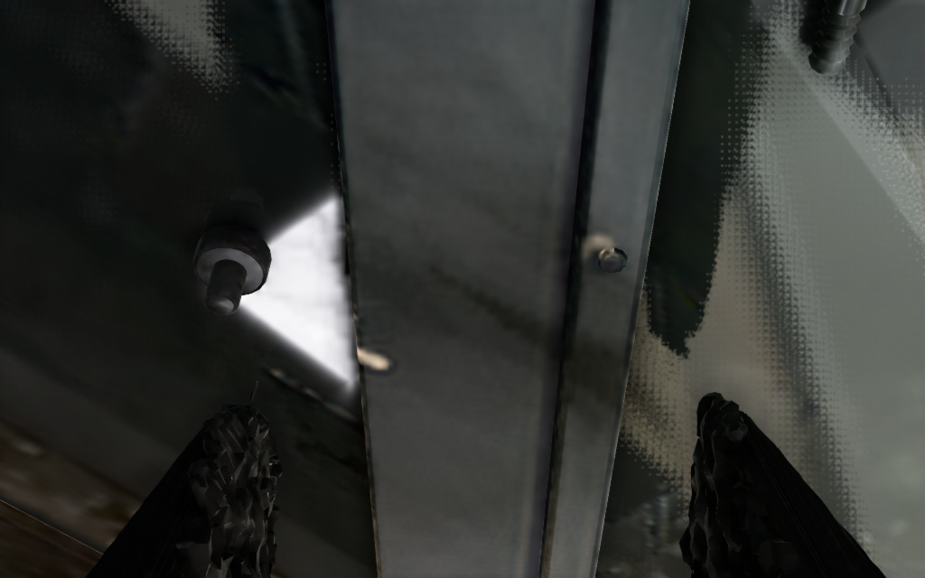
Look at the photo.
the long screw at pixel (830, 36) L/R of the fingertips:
right
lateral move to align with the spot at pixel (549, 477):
0.9 cm to the right
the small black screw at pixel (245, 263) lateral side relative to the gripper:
left
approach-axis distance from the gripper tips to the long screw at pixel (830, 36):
0.6 cm
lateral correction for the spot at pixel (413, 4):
0.6 cm to the left
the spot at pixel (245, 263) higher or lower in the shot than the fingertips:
higher
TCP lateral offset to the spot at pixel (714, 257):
2.3 cm to the right
